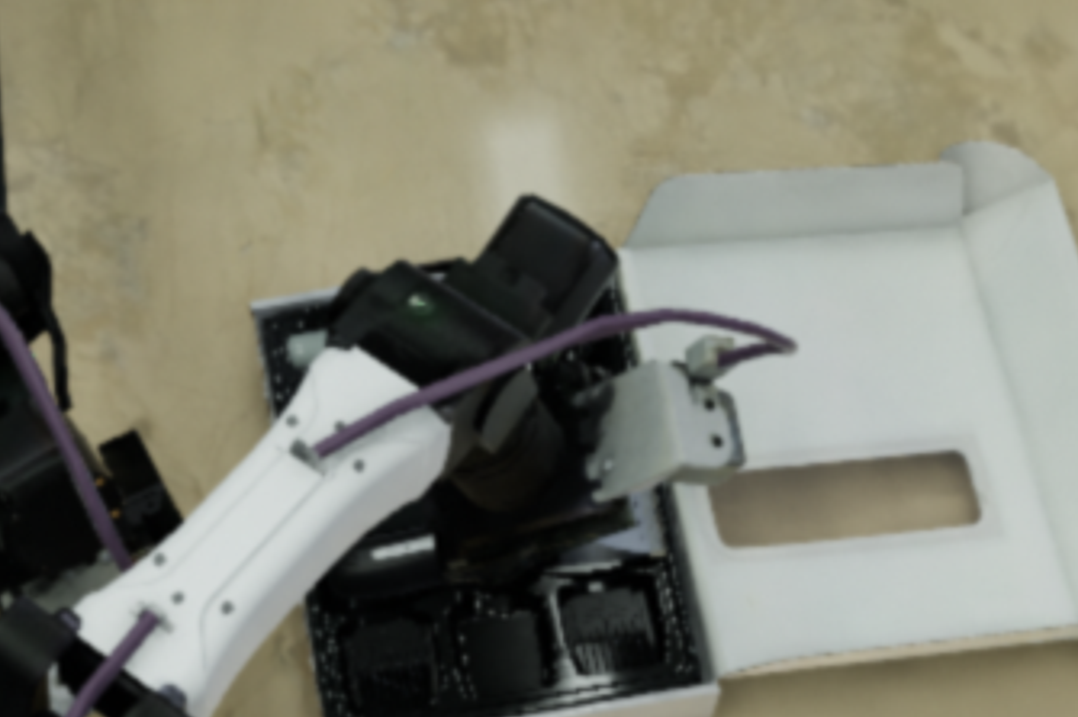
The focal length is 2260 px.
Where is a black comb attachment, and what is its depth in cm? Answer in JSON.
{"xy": [590, 615], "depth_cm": 121.4}
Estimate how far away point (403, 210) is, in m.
1.368
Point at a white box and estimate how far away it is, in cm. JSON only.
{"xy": [995, 516], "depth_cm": 124.1}
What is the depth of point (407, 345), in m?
0.940
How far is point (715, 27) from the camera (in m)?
1.399
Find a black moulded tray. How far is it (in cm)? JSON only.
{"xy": [516, 638], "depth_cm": 122.2}
